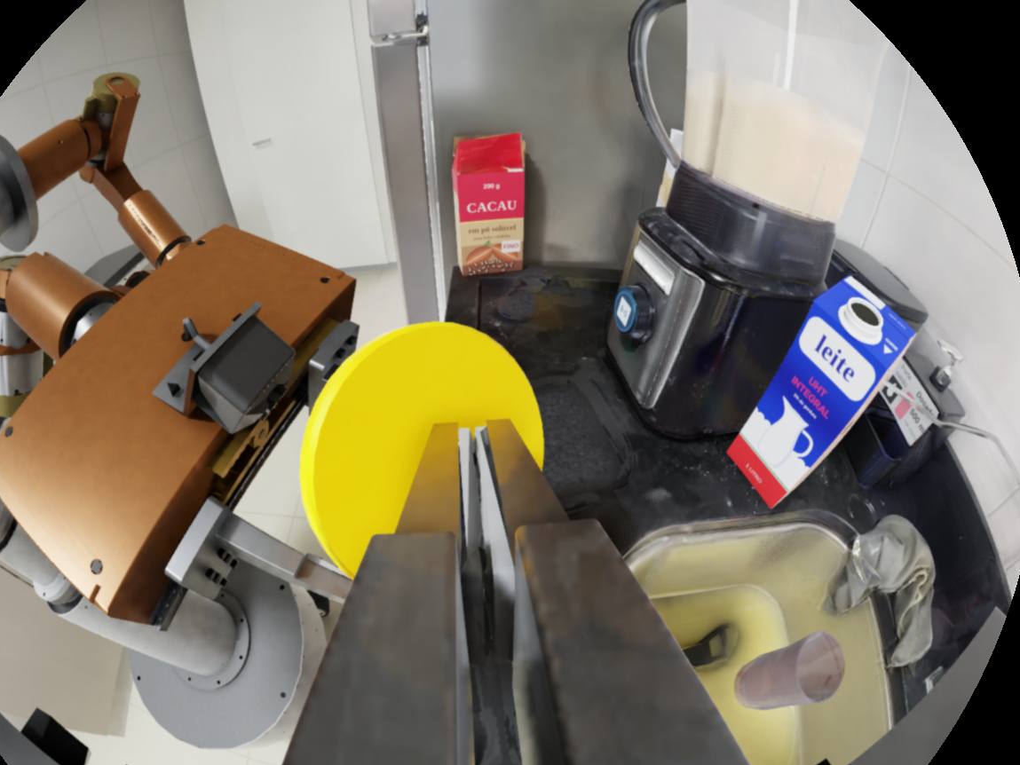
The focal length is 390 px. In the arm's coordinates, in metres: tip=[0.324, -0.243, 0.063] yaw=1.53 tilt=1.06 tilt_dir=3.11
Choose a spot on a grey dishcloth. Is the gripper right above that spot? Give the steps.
Grey dishcloth: at (881, 559)
Spot straight below the gripper: (476, 494)
Gap right in the picture ~ 0.381 m
Gap up in the picture ~ -0.023 m
Picture right, in the arm's axes = (cos(yaw), sin(yaw)) = (cos(1.53), sin(1.53)) = (0.041, 0.999)
Picture up, in the arm's axes = (-sin(yaw), cos(yaw)) = (-0.999, 0.041)
Move = gap right * picture right + gap up * picture up = 0.381 * (0.041, 0.999) + (-0.023) * (-0.999, 0.041) = (0.039, 0.380) m
Target = tip + move = (0.324, -0.243) + (0.039, 0.380) = (0.363, 0.137) m
Distance to move = sqrt(0.039**2 + 0.380**2) = 0.382 m
Lined up (within 0.02 m)? 0.382 >= 0.02, so no
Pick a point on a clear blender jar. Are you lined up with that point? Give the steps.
Clear blender jar: at (746, 206)
Spot straight below the gripper: (476, 494)
Gap right in the picture ~ 0.198 m
Gap up in the picture ~ 0.186 m
Picture right, in the arm's axes = (cos(yaw), sin(yaw)) = (cos(1.53), sin(1.53)) = (0.041, 0.999)
Picture up, in the arm's axes = (-sin(yaw), cos(yaw)) = (-0.999, 0.041)
Move = gap right * picture right + gap up * picture up = 0.198 * (0.041, 0.999) + 0.186 * (-0.999, 0.041) = (-0.178, 0.205) m
Target = tip + move = (0.324, -0.243) + (-0.178, 0.205) = (0.146, -0.038) m
Distance to move = sqrt((-0.178)**2 + 0.205**2) = 0.271 m
Lined up (within 0.02 m)? 0.271 >= 0.02, so no
